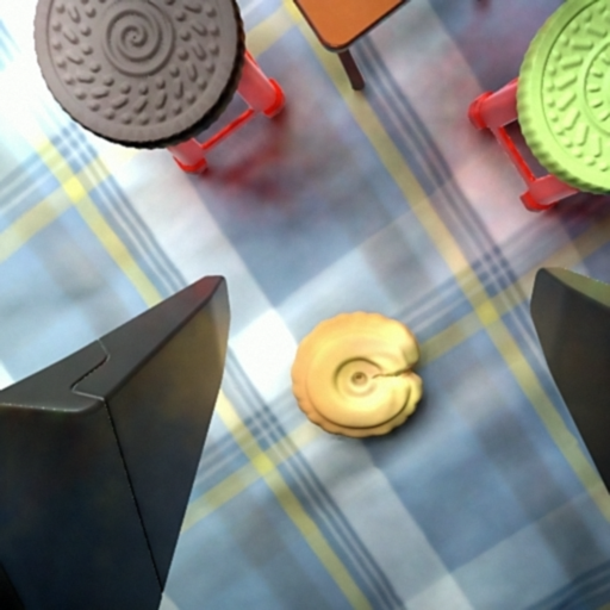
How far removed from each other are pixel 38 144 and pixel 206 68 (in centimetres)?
8.3

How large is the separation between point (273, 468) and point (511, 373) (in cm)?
8.5

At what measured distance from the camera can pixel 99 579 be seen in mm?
61

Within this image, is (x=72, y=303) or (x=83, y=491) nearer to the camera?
(x=83, y=491)

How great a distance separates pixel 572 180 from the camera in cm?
11.6

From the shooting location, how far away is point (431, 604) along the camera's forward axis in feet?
0.61

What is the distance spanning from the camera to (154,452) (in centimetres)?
7.4

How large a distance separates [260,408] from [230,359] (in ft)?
0.06

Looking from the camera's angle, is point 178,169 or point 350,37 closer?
point 350,37

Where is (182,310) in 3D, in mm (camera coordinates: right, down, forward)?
(-20, 1, 88)

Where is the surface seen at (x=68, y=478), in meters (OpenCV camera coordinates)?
(-0.024, 0.018, 0.054)

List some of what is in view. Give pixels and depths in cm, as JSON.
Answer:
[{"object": "small tart", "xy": [353, 363], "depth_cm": 16.7}, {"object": "red stool", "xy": [266, 97], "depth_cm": 14.9}]

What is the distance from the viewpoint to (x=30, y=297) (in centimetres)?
17.6

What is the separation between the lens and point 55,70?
117mm

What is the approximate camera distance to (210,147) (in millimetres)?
156

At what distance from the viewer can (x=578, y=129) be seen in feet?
0.37

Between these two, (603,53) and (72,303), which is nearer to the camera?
(603,53)

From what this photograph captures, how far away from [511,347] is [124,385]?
0.14m
